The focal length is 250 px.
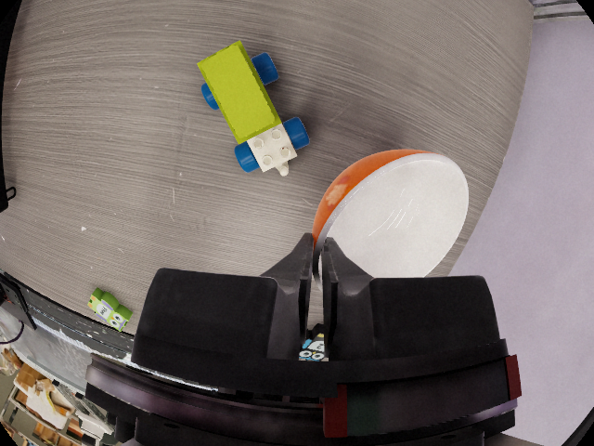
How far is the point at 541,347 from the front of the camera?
0.536 ft

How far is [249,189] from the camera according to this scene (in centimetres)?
23.6

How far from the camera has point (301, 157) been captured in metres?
0.227

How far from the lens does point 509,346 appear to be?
0.212m

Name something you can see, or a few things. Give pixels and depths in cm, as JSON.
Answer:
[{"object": "green toy", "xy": [114, 312], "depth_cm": 27.4}]

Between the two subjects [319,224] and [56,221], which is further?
[56,221]

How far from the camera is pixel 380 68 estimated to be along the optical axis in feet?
0.632

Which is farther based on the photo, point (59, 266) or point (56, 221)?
point (59, 266)

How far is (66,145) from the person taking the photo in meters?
0.188

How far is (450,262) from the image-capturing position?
0.303 meters

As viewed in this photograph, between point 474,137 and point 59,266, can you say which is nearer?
point 474,137

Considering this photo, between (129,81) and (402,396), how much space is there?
0.929ft

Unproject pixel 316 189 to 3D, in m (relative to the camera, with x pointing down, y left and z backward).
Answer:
(-0.033, -0.019, -0.241)

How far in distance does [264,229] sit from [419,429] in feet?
0.783

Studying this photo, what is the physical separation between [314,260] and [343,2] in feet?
0.755

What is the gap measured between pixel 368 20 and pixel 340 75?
0.222 ft

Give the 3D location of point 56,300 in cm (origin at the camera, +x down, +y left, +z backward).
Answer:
(14.4, 44.7, -28.4)

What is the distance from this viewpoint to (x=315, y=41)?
179 millimetres
